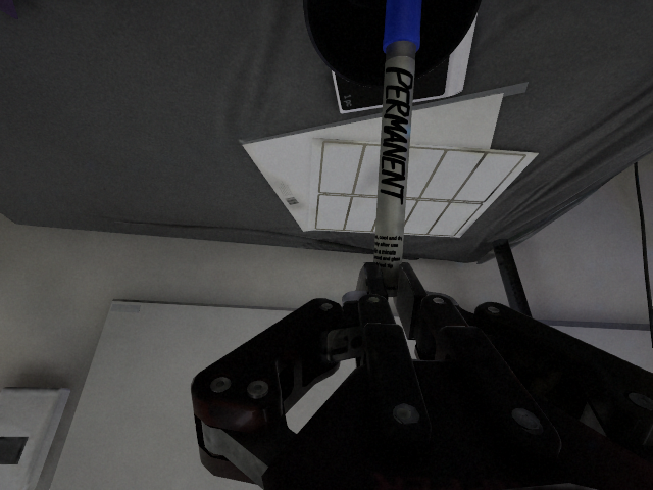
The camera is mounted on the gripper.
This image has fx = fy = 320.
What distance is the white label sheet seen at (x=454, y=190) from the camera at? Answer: 18.2 inches.
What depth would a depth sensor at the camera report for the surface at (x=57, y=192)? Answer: 19.3 inches.
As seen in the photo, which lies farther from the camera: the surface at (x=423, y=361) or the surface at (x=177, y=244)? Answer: The surface at (x=177, y=244).
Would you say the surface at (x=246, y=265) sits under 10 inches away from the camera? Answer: Nope.
